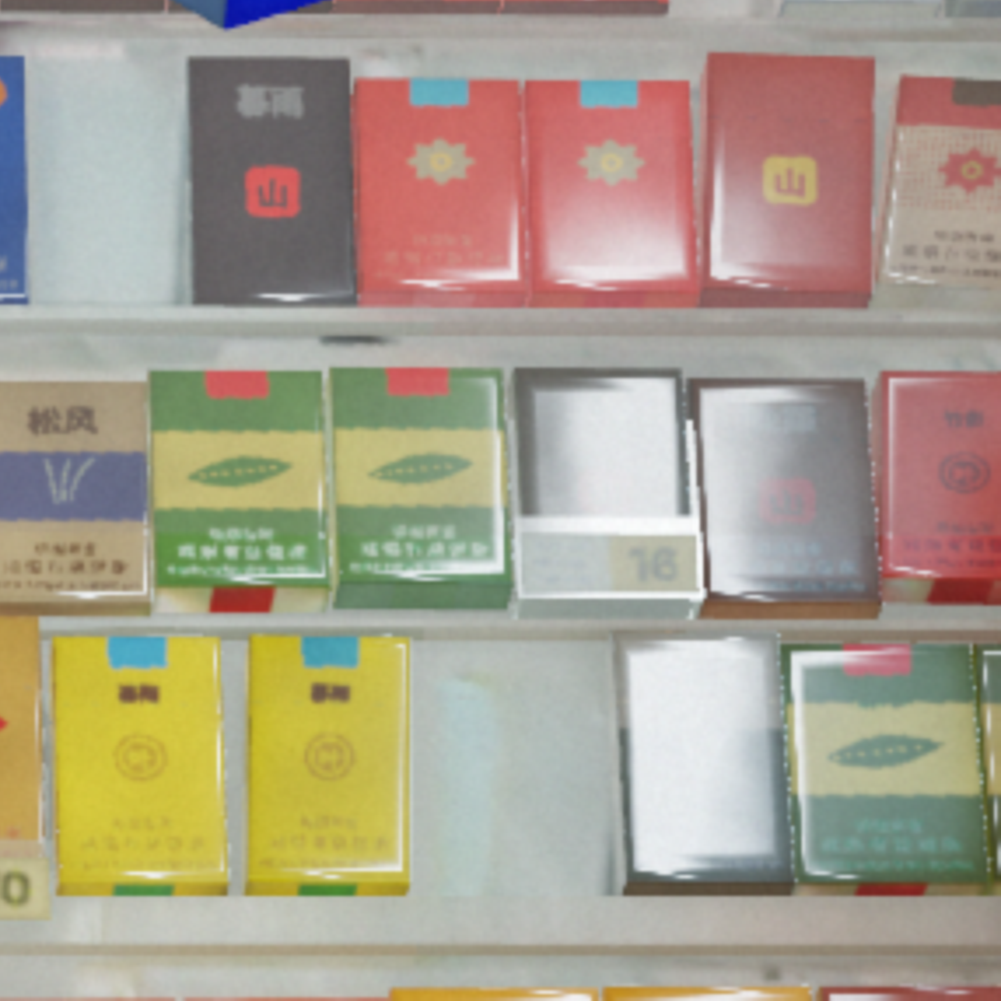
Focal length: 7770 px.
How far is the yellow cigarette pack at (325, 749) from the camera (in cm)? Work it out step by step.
True size: about 8.4 cm
Edges: (325, 637), (325, 895)
Size in the image = 895 - 637 = 258 px
Distance from the camera = focal length * true size / size in the image = 7770 * 8.4 / 258 = 253.0 cm
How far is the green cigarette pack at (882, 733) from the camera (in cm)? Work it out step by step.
True size: about 8.2 cm
Edges: (878, 644), (891, 895)
Size in the image = sqrt((891 - 878)^2 + (895 - 644)^2) = 251 px
Distance from the camera = focal length * true size / size in the image = 7770 * 8.2 / 251 = 253.8 cm
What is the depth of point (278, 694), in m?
2.43
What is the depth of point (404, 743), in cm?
242.5
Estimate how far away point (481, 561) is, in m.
2.45
